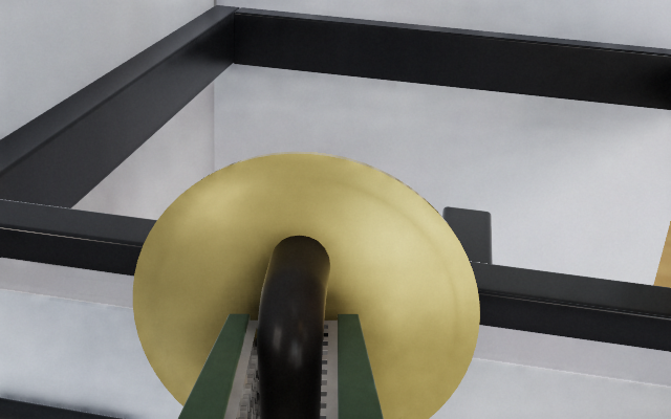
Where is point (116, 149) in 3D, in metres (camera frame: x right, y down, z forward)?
(-0.114, -0.031, 0.421)

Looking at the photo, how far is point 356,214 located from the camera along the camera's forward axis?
182 millimetres

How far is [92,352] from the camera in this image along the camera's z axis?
0.264 metres

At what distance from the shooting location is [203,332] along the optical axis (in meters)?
0.195

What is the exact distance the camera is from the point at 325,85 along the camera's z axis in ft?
2.089

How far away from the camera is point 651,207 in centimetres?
63.4

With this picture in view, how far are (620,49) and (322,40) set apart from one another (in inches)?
8.39

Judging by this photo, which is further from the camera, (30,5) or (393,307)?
(30,5)

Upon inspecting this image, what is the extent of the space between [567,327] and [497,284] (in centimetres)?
2.5

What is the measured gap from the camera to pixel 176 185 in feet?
1.936

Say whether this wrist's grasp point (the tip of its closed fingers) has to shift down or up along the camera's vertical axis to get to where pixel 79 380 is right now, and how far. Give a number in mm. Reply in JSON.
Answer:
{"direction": "down", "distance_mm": 22}

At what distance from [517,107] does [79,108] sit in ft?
1.152

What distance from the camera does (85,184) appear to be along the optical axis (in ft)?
1.275

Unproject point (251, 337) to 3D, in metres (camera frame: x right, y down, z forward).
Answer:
(-0.018, 0.027, 0.170)

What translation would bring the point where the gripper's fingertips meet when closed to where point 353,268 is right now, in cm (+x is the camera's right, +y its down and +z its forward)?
(1.4, -2.2, 0.4)

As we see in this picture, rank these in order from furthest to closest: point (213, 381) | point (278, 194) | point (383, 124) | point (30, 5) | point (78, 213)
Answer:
point (383, 124), point (30, 5), point (78, 213), point (278, 194), point (213, 381)

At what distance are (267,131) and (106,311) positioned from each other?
1.365 ft

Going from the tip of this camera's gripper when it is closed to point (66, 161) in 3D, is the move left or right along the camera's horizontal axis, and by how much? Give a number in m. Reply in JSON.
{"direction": "left", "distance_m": 0.112}

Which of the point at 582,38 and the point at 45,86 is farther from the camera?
the point at 582,38

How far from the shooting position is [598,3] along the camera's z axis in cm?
57.8

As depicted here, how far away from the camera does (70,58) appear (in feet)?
1.320

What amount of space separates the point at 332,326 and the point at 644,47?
0.483 m

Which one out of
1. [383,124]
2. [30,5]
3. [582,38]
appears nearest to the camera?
[30,5]

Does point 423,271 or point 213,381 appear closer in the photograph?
point 213,381

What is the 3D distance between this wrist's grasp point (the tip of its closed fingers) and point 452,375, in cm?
4.4

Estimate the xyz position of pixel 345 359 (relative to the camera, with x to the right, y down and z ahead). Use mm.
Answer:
(2, 29, 158)

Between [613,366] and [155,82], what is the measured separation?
313 millimetres
